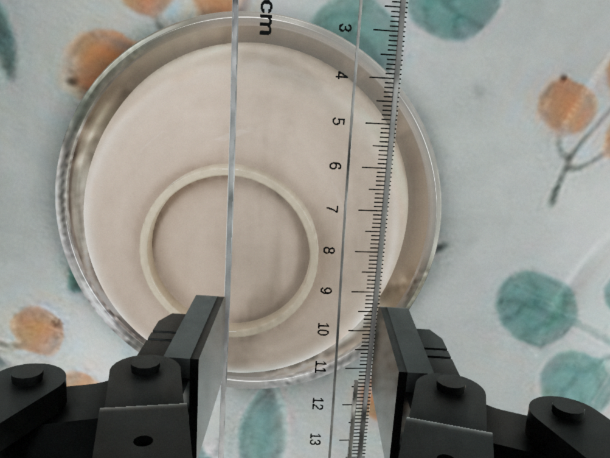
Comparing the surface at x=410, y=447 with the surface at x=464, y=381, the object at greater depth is the surface at x=464, y=381.
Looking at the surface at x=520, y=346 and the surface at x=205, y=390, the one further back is the surface at x=520, y=346.
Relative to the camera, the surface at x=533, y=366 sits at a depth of 272 mm.
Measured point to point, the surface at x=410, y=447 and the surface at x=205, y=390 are 58 mm apart.
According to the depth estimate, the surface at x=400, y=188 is 223 mm from the camera.
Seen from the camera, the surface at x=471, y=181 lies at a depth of 253 mm.
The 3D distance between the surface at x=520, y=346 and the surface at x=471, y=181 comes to 73 mm.
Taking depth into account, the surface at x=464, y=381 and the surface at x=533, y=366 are 175 mm apart.
